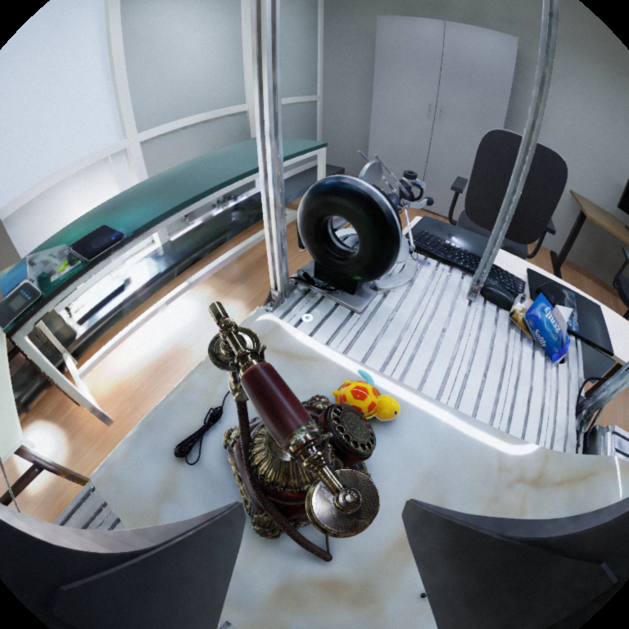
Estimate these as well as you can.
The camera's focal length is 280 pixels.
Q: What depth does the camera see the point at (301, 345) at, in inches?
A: Depth: 21.8 inches.
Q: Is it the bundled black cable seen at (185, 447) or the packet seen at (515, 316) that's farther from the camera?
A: My answer is the packet.
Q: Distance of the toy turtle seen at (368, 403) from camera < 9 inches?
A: No
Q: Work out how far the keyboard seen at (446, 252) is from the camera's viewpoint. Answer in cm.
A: 75.9 centimeters or so.
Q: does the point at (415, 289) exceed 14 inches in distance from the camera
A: Yes
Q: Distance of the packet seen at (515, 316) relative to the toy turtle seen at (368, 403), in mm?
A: approx 451 millimeters
